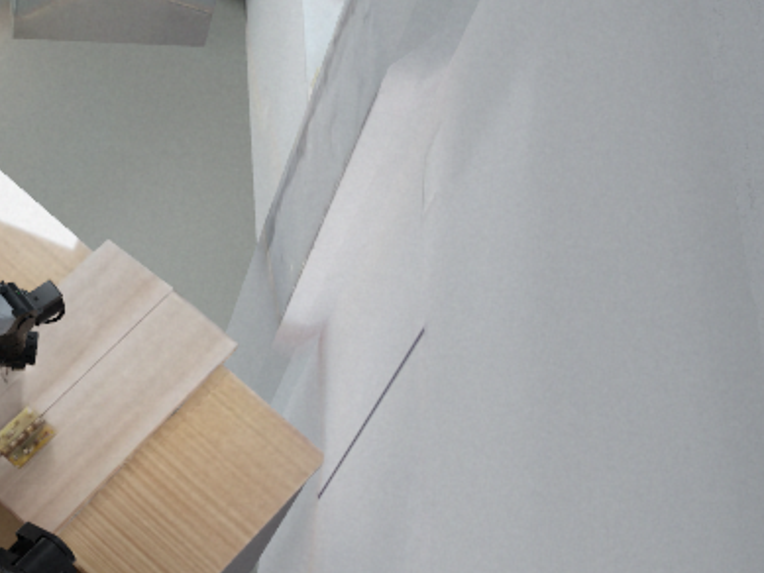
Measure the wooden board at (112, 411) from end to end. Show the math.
True span: about 54.3 cm
Opposite edges: (9, 514), (206, 318)
Apparent span = sqrt((206 - 9)^2 + (514 - 318)^2) = 278 px
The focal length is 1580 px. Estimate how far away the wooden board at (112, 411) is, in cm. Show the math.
Depth = focal length * true span / apparent span = 1580 * 54.3 / 278 = 308.6 cm
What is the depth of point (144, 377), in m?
3.007
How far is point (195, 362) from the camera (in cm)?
303.4
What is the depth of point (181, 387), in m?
3.007
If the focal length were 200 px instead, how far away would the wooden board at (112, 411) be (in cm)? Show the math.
Depth = focal length * true span / apparent span = 200 * 54.3 / 278 = 39.1 cm
